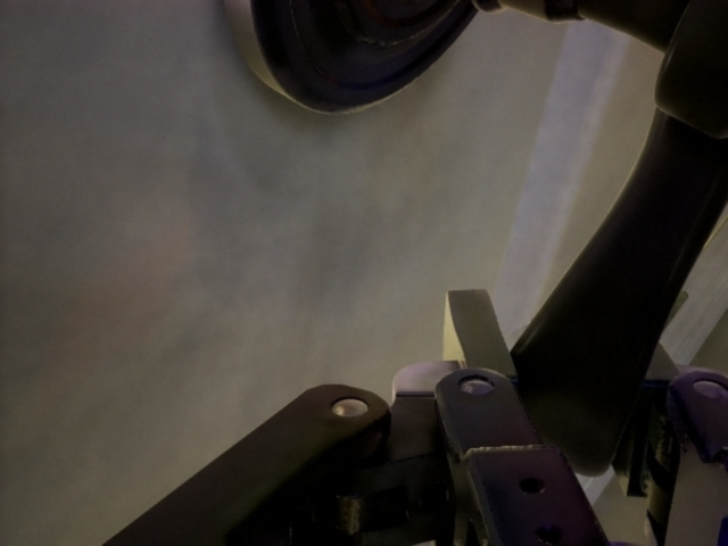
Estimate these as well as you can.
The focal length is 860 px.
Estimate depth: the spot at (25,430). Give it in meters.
0.113 m.
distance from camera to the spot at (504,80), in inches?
7.3 in.
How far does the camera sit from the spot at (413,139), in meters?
0.163 m.
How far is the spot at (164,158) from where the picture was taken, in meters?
0.105 m.
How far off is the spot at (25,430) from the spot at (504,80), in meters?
0.120 m.
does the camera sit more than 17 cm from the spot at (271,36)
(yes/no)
No.
